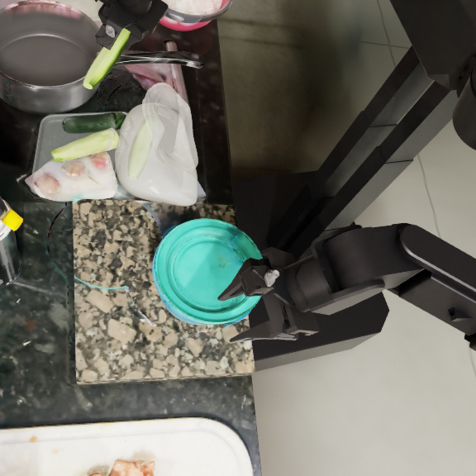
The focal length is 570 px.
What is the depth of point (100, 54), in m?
0.946
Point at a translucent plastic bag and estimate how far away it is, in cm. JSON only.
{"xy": [157, 166], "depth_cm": 98.0}
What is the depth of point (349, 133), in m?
1.309
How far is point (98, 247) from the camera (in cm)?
95.8
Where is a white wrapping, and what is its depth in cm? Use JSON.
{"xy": [77, 186], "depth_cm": 100.4}
